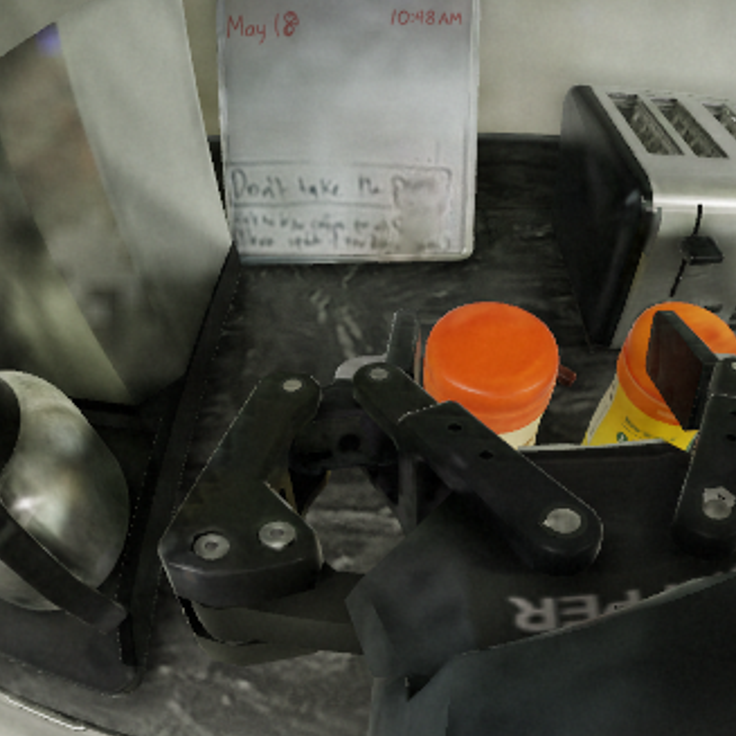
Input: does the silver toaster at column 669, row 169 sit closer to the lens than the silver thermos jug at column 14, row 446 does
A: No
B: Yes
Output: A: No
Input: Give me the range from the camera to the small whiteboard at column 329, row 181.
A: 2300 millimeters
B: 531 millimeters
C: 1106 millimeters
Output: B: 531 millimeters
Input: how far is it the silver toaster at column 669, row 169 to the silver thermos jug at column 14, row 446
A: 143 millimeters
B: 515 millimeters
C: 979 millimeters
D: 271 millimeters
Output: B: 515 millimeters
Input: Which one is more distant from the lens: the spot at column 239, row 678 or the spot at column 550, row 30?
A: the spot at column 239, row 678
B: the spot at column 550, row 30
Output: B: the spot at column 550, row 30
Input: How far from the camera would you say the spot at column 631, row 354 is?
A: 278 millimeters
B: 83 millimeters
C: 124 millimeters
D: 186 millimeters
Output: A: 278 millimeters
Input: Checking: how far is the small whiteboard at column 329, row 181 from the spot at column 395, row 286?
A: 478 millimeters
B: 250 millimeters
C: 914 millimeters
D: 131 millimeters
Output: D: 131 millimeters
